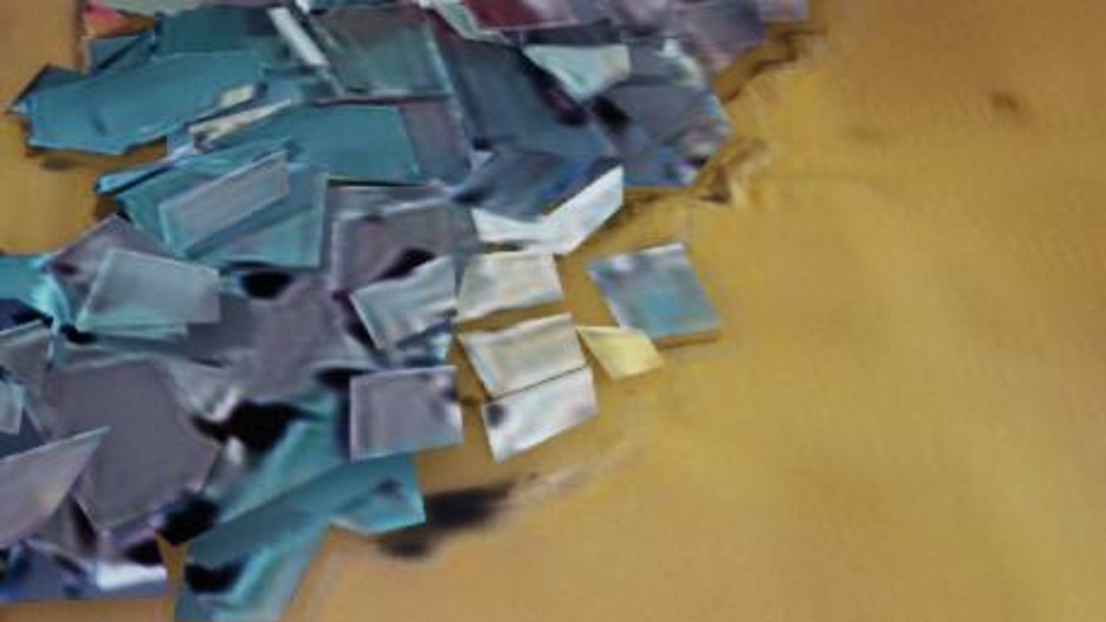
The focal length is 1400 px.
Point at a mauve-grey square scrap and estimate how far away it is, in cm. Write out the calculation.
Location: (427, 405)
Edge pixels: (351, 418), (459, 406)
Apparent span = √((459 − 351)² + (418 − 406)²) = 109 px
Actual span ≈ 2.8 cm
Depth = focal length × actual span / apparent span = 1400 × 2.8 / 109 = 36.0 cm
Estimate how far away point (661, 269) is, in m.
0.398
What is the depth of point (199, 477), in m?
0.348
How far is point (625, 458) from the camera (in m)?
0.359
